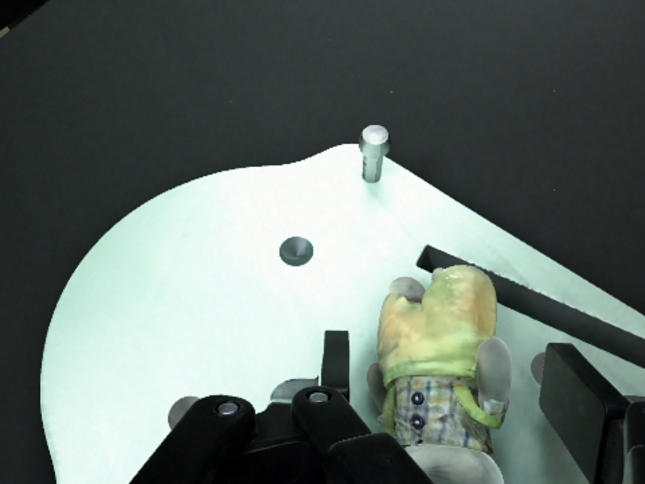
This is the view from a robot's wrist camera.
The image puts the white bunny toy at (437, 352) at a depth of 15 cm.
The surface at (449, 23) sits 31 cm from the camera.
Between the surface at (167, 135) and the white bunny toy at (437, 352), the distance is 18 cm.
As the crow flies, the surface at (132, 132) to the surface at (389, 92) is 13 cm.
The actual distance between the surface at (128, 399) and the surface at (449, 23) is close to 26 cm.
The range from the camera to the surface at (597, 75) is 29 cm.
Of the surface at (128, 399) and the surface at (132, 132), the more remote from the camera is the surface at (132, 132).
In this image, the depth of the surface at (389, 92) is roughly 28 cm.
